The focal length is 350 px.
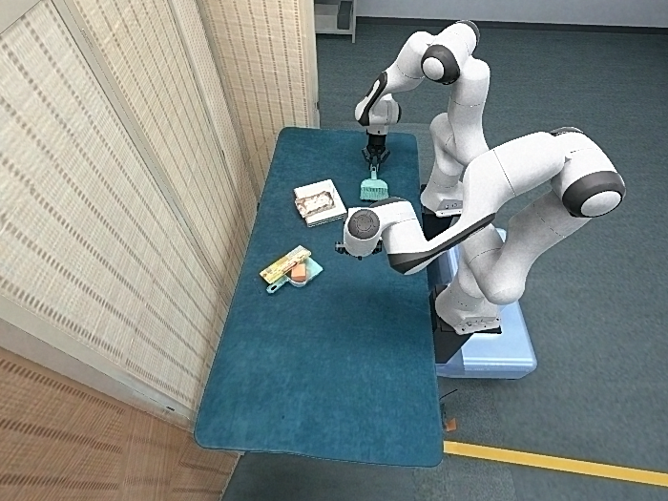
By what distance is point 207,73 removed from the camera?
1.362 metres

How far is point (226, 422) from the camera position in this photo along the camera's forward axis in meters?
1.059

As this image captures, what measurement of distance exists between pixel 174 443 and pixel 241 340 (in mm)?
317

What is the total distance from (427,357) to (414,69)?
3.024 feet

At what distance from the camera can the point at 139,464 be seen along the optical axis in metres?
0.906

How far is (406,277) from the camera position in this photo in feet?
4.269

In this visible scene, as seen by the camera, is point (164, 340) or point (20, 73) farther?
point (164, 340)

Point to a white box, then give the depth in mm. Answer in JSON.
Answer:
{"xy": [324, 215], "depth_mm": 1430}

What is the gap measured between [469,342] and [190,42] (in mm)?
1644

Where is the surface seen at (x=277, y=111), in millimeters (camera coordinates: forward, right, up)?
(1751, -285, 723)

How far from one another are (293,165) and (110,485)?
4.075 feet

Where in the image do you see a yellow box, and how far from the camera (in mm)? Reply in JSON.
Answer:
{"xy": [293, 260], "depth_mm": 1270}

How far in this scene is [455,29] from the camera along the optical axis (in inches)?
36.56

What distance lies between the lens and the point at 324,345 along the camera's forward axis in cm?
117.0

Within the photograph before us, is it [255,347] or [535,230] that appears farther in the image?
[255,347]

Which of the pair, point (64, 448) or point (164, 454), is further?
point (164, 454)

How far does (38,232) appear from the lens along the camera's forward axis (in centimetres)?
54.4

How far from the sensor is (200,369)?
3.878ft

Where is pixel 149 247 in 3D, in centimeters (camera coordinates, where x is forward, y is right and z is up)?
(86.1, -44.1, 1.1)
